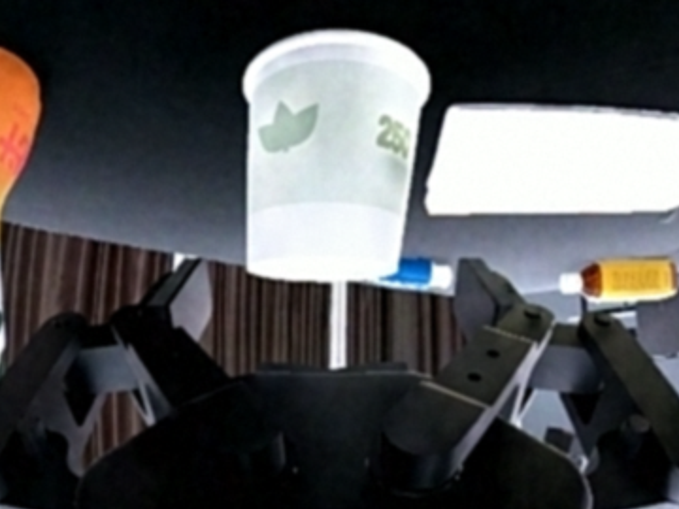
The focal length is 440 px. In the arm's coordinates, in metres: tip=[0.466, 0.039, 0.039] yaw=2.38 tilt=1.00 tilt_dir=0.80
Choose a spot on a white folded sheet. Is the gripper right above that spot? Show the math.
White folded sheet: pixel (523, 157)
Where the gripper would land: (332, 258)
Error right in the picture ~ 0.101 m
Error up in the picture ~ -0.050 m (measured parallel to the ground, though from here the point appears above the landing spot)
Picture right, in the arm's axes = (cos(yaw), sin(yaw)) = (cos(2.38), sin(2.38)) = (-0.724, 0.690)
Picture up, in the arm's axes = (-sin(yaw), cos(yaw)) = (-0.690, -0.724)
Move = error right * picture right + error up * picture up = 0.101 * (-0.724, 0.690) + (-0.050) * (-0.690, -0.724) = (-0.039, 0.106) m
New position = tip + move = (0.466, 0.039) + (-0.039, 0.106) = (0.427, 0.145) m
Length of the move = sqrt((-0.039)**2 + 0.106**2) = 0.113 m
Lined up (within 0.02 m)? 0.113 >= 0.02, so no
